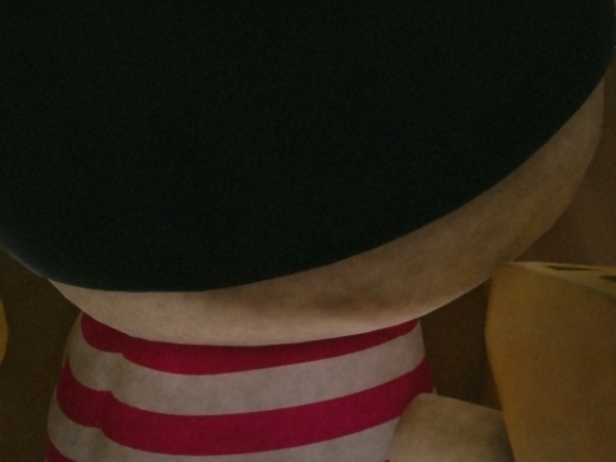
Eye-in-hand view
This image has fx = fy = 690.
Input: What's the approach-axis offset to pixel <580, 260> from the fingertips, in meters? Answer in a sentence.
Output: Along where the gripper points, the separation between its tips and pixel <580, 260> is 0.025m.
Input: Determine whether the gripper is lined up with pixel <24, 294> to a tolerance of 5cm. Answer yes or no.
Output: No
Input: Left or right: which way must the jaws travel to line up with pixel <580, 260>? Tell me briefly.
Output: Measured against the claw, pixel <580, 260> lies right.
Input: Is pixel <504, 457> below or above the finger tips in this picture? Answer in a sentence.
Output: In the picture, pixel <504, 457> is below the finger tips.
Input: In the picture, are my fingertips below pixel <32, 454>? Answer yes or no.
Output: No.
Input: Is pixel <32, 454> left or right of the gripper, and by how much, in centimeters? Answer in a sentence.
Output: The off-center distance of pixel <32, 454> from the gripper centerline is 6.3cm to the left.
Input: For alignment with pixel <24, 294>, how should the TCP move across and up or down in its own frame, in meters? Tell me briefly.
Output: Go 0.063m to the left and 0.034m down.
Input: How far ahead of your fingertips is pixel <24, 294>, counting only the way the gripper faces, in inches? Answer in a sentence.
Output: Along where the gripper points, the separation between its tips and pixel <24, 294> is 2.5in.
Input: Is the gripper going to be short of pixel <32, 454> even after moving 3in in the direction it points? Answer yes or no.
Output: No
